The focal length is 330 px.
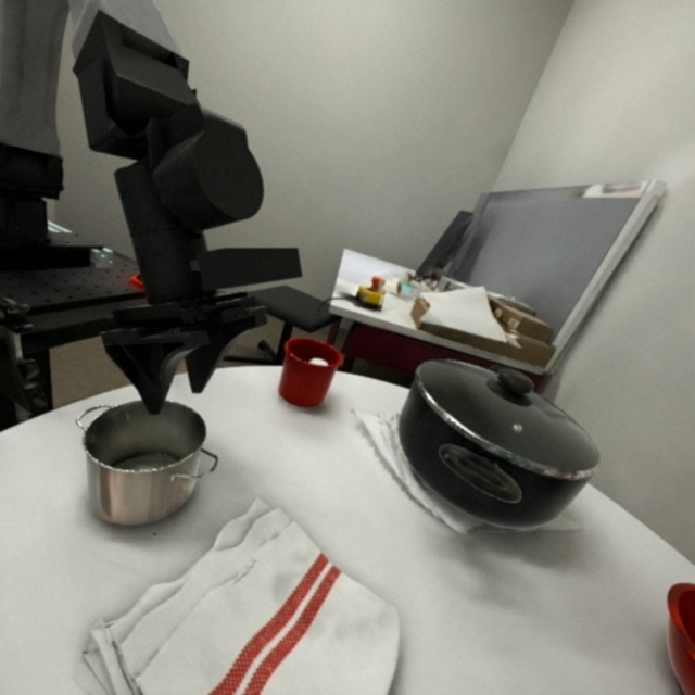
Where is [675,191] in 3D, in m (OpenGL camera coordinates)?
(0.910, 0.432, -0.928)

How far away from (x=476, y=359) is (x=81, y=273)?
1.083m

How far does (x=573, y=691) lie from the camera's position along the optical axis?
278mm

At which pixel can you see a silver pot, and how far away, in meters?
[122, 463], 0.340 meters

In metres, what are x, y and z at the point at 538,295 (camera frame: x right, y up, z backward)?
(0.754, 0.204, -1.325)

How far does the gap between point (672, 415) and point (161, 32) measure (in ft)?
3.606

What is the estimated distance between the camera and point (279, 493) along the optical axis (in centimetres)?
36.5

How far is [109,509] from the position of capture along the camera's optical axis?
0.279 m

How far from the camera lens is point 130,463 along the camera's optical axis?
34.3cm

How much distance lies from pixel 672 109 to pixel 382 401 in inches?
51.59

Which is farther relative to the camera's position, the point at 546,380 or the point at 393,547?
the point at 546,380

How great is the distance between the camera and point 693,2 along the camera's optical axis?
3.505 feet

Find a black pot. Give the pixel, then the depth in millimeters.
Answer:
(518, 492), 304 millimeters

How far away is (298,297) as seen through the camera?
1870 millimetres

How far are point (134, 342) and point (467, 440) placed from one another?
1.098 ft

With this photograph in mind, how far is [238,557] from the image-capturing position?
10.58 inches

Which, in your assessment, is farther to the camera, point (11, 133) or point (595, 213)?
point (595, 213)

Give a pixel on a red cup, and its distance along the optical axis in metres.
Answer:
[311, 378], 0.491 metres

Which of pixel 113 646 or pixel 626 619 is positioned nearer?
pixel 113 646

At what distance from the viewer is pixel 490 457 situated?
14.05 inches
